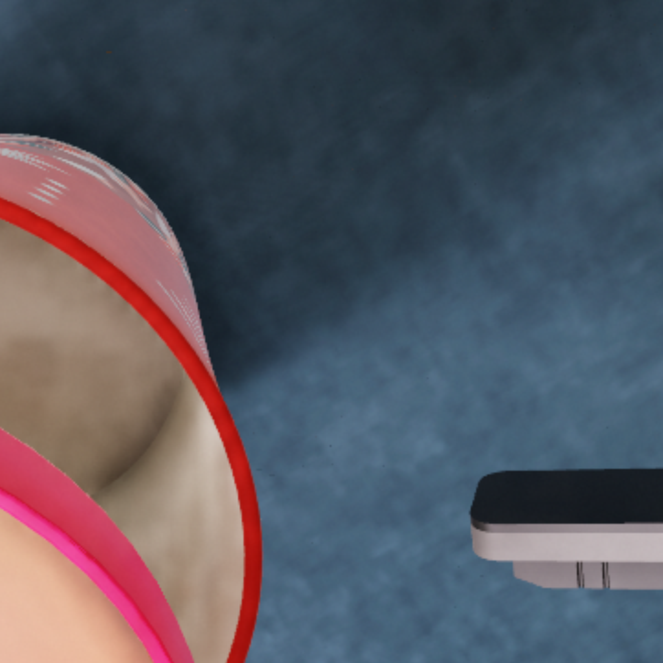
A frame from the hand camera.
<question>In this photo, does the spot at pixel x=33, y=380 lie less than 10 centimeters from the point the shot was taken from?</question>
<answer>no</answer>
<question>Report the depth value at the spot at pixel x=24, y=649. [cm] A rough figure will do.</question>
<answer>12</answer>
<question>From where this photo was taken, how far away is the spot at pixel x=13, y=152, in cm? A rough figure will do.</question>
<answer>21</answer>
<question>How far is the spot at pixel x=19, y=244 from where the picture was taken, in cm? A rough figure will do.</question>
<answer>25</answer>
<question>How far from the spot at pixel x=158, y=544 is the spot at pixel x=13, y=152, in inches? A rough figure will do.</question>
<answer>3</answer>
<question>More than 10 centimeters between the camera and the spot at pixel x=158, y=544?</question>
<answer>yes</answer>
